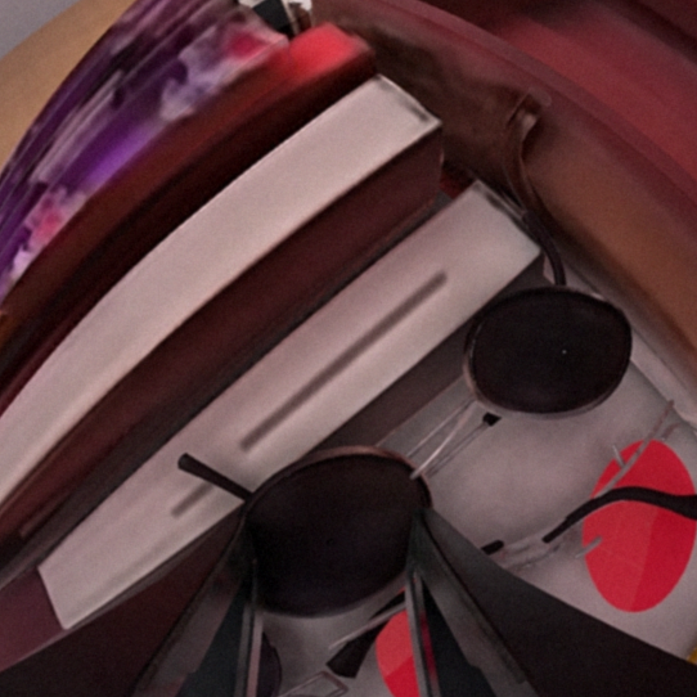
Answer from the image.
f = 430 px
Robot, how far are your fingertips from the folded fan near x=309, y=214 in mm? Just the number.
72
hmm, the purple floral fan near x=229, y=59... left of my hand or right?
left
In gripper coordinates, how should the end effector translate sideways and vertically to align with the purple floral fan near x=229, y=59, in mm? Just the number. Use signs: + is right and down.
[-23, -107]
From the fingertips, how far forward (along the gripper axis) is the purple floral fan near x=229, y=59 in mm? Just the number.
31
